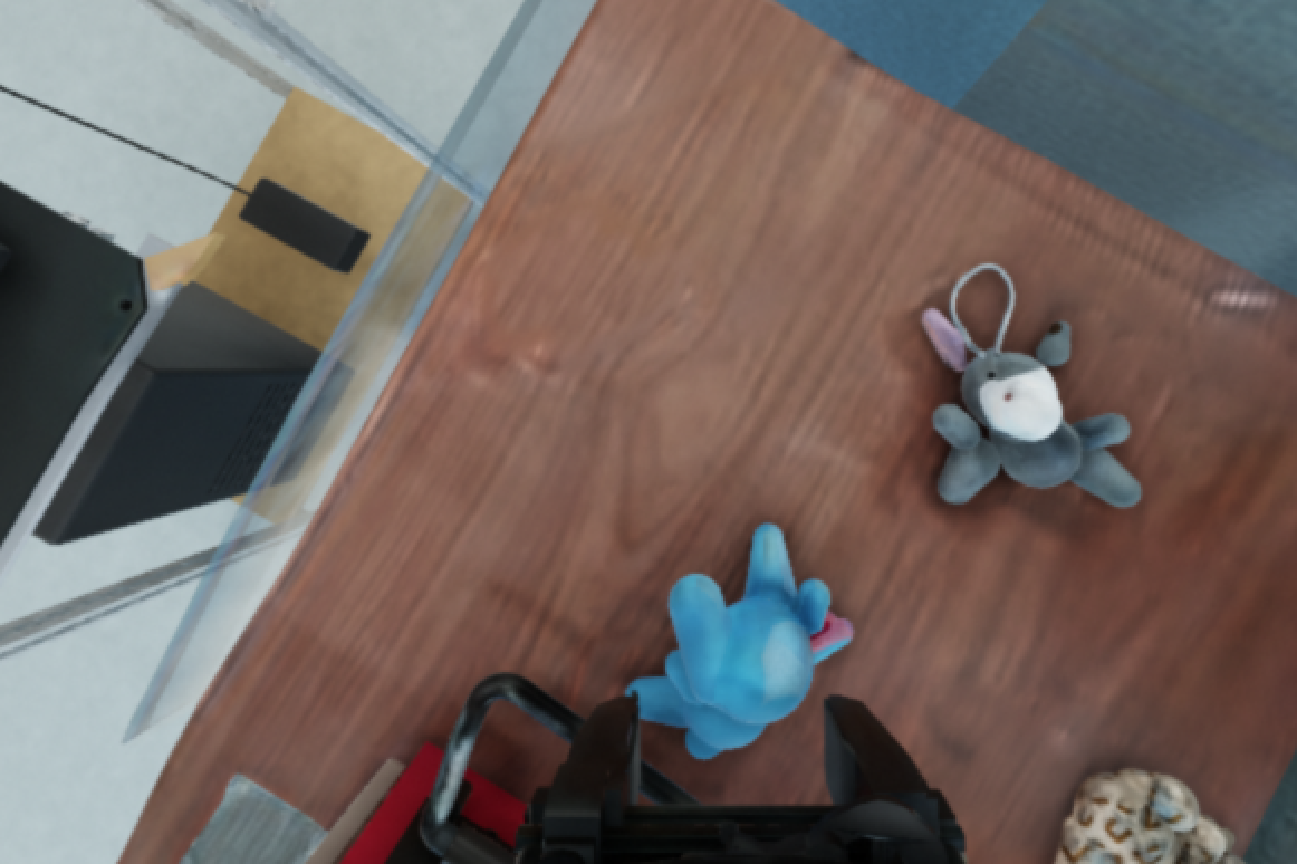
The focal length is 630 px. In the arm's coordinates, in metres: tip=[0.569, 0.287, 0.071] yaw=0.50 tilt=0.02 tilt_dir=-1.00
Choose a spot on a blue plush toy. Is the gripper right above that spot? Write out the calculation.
Blue plush toy: pixel (722, 697)
Going straight down, the gripper lands at: (728, 695)
Offset right in the image ≈ -0.002 m
Offset up in the image ≈ -0.001 m
Image right, in the arm's axes = (cos(yaw), sin(yaw)) = (cos(0.50), sin(0.50)) = (0.878, 0.479)
Image up, in the arm's axes = (-sin(yaw), cos(yaw)) = (-0.479, 0.878)
Move = offset right * image right + offset up * image up = -0.002 * (0.878, 0.479) + (-0.001) * (-0.479, 0.878) = (-0.001, -0.002) m
Goal = tip + move = (0.569, 0.287) + (-0.001, -0.002) = (0.568, 0.285) m
Distance to move = sqrt((-0.001)^2 + (-0.002)^2) = 0.002 m
Lined up (within 0.02 m)? 0.002 < 0.02, so yes
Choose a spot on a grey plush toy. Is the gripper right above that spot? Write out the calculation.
Grey plush toy: pixel (1010, 402)
Going straight down, the gripper lands at: (728, 695)
Offset right in the image ≈ 0.098 m
Offset up in the image ≈ 0.096 m
Image right, in the arm's axes = (cos(yaw), sin(yaw)) = (cos(0.50), sin(0.50)) = (0.878, 0.479)
Image up, in the arm's axes = (-sin(yaw), cos(yaw)) = (-0.479, 0.878)
Move = offset right * image right + offset up * image up = 0.098 * (0.878, 0.479) + 0.096 * (-0.479, 0.878) = (0.040, 0.131) m
Goal = tip + move = (0.569, 0.287) + (0.040, 0.131) = (0.609, 0.418) m
Distance to move = sqrt(0.040^2 + 0.131^2) = 0.137 m
Lined up (within 0.02 m)? 0.137 >= 0.02, so no
